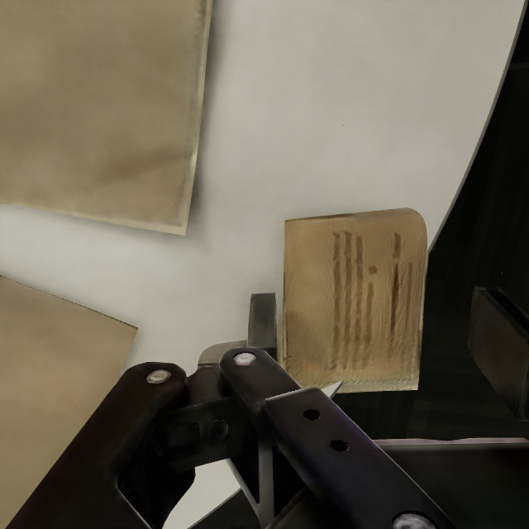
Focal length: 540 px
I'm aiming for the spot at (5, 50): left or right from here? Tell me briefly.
Left.
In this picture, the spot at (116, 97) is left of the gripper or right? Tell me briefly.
Left, no doubt.
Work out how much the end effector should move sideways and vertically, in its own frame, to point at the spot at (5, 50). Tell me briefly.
It's 10.5 cm left and 7.6 cm up.
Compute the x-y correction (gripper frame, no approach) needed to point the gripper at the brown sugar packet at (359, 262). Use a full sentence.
It's 0.3 cm left and 1.4 cm up in the gripper's frame.
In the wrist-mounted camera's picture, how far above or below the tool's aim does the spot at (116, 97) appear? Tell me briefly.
6.4 cm up relative to the gripper axis.
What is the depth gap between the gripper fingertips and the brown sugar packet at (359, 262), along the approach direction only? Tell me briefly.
Something like 0.8 cm.
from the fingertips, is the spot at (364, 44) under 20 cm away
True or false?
True.
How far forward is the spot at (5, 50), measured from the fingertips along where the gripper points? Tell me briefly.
0.8 cm forward.
